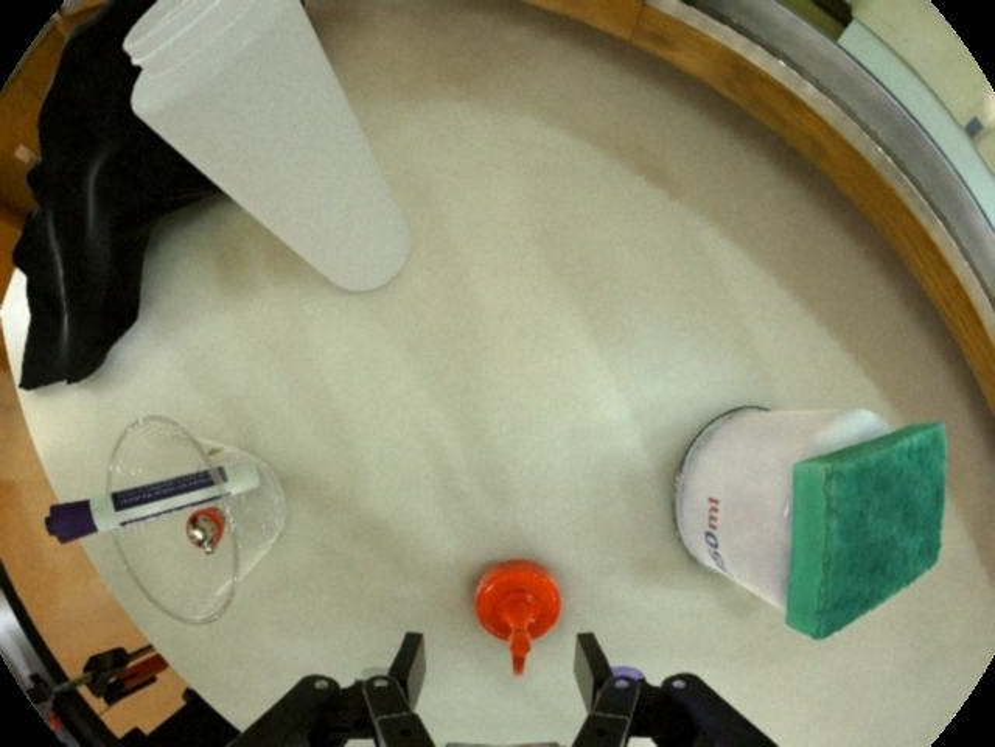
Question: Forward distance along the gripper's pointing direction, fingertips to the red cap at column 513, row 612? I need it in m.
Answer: ~0.009 metres

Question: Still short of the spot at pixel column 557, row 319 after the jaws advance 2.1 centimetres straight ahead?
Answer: Yes

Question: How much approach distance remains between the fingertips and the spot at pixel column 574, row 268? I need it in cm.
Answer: ~3.3 centimetres

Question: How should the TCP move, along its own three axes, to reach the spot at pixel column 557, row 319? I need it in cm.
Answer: 2.9 centimetres right, 15.4 centimetres up, 3.4 centimetres forward

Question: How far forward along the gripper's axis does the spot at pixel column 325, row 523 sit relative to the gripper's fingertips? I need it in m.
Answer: ~0.039 metres

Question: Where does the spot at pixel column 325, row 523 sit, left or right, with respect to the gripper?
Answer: Left

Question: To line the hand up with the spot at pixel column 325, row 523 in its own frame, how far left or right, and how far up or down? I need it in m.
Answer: 0.094 metres left, 0.045 metres up

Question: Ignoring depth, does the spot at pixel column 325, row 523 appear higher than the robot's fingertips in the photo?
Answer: Yes

